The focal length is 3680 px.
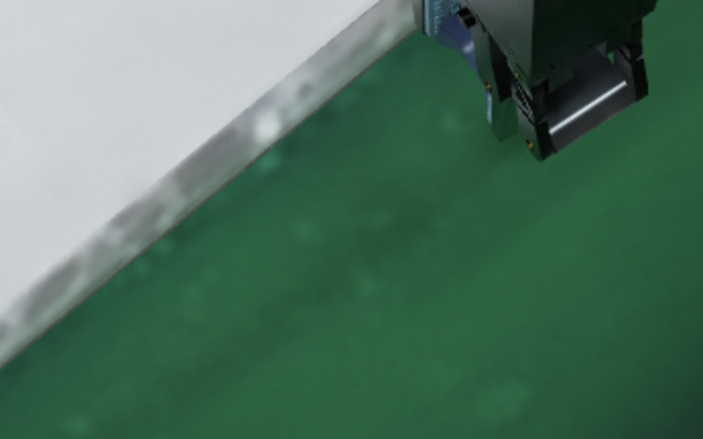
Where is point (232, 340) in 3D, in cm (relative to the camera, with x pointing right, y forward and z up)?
(-3.5, 108.5, -3.6)

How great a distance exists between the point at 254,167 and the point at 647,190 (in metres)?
0.117

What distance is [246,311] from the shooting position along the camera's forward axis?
108.7 cm

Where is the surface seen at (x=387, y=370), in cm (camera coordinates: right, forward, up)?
(1.0, 108.1, -4.4)

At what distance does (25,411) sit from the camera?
1.080 meters

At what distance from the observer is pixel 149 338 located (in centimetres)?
108.6

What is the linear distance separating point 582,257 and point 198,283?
0.114 m

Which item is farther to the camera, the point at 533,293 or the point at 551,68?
the point at 533,293

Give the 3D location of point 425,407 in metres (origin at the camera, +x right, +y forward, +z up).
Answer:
(0.022, 1.078, -0.055)

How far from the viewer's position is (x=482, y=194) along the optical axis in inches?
43.13

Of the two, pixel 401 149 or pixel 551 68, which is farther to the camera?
pixel 401 149

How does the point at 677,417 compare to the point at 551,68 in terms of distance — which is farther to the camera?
the point at 677,417

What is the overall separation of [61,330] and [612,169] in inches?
6.71

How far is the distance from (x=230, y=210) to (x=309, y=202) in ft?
0.078

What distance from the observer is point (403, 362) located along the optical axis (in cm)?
108.2

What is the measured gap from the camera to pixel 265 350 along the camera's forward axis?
1084 millimetres

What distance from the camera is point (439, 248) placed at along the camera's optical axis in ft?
3.580

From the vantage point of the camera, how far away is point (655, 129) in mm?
1100

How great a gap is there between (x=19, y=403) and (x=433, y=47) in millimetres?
164

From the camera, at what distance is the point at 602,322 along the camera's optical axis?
1084mm
